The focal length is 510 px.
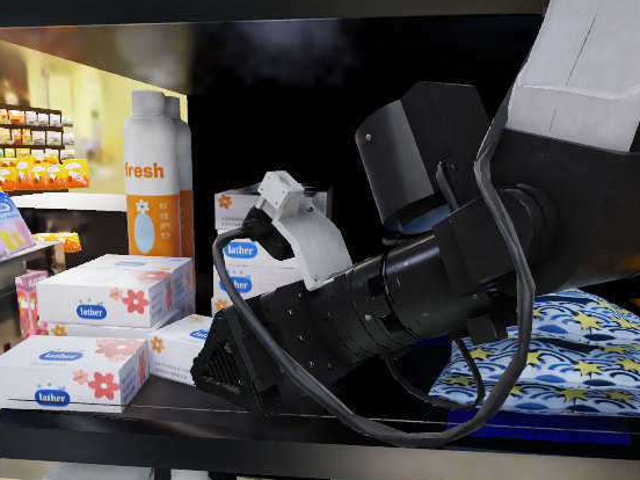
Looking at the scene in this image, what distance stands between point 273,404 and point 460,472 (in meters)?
0.123

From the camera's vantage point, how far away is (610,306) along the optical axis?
0.338m

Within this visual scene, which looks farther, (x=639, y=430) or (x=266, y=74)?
(x=266, y=74)

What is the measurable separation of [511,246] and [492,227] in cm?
6.3

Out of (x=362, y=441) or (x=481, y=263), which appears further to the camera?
(x=362, y=441)

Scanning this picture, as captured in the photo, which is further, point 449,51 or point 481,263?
point 449,51

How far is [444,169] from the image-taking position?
10.04 inches

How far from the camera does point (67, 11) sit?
282 mm

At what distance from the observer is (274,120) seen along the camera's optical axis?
2.322 ft

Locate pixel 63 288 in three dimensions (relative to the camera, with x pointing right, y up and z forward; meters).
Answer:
(-0.215, -0.040, 0.415)

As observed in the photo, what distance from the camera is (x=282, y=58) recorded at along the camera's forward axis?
1.341ft

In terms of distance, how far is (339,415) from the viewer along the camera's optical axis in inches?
7.17

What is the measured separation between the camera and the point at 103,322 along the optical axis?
1.371 feet

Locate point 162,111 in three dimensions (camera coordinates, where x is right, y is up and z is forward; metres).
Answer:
(-0.166, 0.134, 0.541)

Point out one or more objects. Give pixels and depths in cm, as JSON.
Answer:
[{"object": "soap box", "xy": [133, 292], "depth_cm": 41.2}]

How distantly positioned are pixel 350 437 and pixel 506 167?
7.96 inches

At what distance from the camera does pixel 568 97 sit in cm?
19.5

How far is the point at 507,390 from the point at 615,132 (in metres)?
0.107
